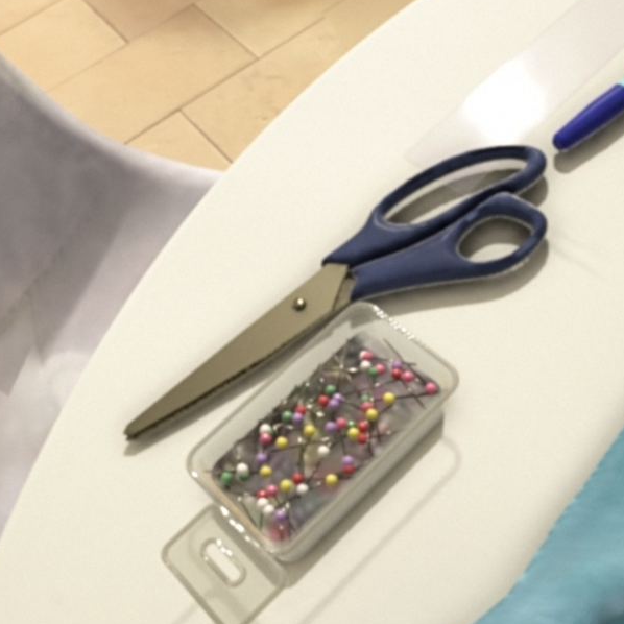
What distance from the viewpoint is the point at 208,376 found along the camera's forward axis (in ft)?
1.216

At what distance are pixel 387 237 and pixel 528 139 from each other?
0.274ft

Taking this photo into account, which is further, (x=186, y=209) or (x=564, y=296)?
(x=186, y=209)

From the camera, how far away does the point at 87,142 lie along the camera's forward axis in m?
0.800

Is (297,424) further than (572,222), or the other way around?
(572,222)

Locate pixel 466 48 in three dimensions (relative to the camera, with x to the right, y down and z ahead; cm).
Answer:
(7.4, -12.6, 45.3)

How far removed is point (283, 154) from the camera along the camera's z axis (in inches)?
17.17

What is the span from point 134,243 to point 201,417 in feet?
1.640

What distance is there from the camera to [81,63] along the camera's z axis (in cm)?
170.6

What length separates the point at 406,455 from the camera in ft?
1.134

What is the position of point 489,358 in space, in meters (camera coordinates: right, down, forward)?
(0.066, 0.017, 0.361)

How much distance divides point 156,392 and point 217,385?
27 millimetres

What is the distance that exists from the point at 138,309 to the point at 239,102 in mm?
1225

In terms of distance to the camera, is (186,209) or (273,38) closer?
(186,209)

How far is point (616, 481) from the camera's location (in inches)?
12.24

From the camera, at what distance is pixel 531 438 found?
0.341 metres

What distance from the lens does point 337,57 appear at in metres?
1.593
